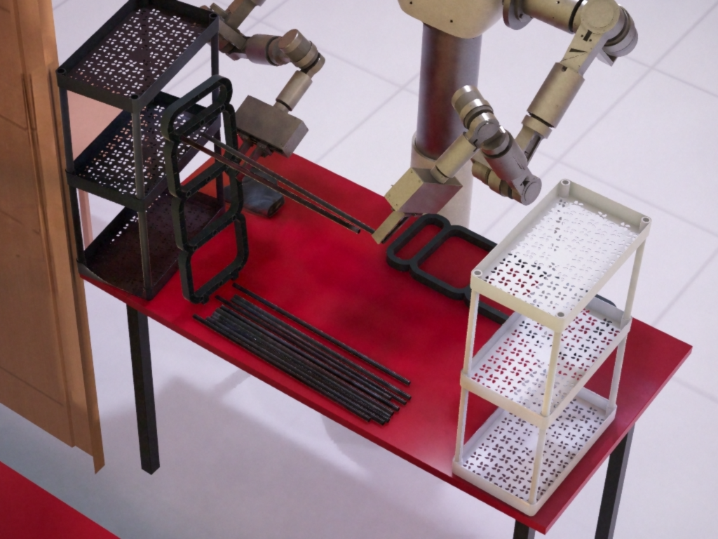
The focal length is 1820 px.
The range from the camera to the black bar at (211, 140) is 3.89 meters.
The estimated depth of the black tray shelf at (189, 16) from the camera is 4.07 meters.
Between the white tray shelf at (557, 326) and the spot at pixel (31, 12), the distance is 1.33 meters.
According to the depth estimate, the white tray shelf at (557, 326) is 3.39 meters from the camera.
